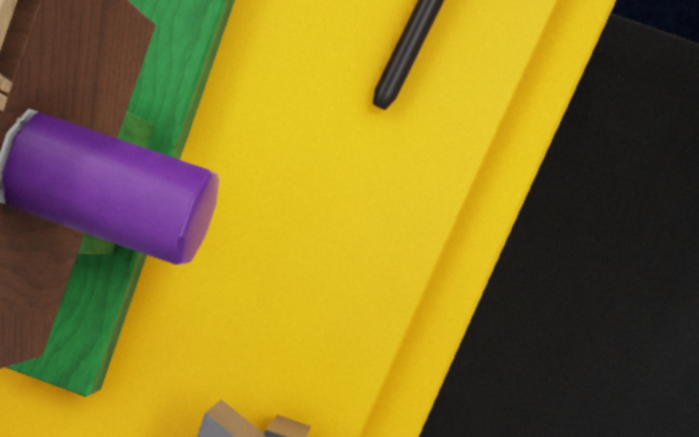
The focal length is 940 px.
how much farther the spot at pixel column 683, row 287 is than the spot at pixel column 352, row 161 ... 0.106 m
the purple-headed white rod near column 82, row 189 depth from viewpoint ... 0.172 m
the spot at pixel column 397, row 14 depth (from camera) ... 0.316 m
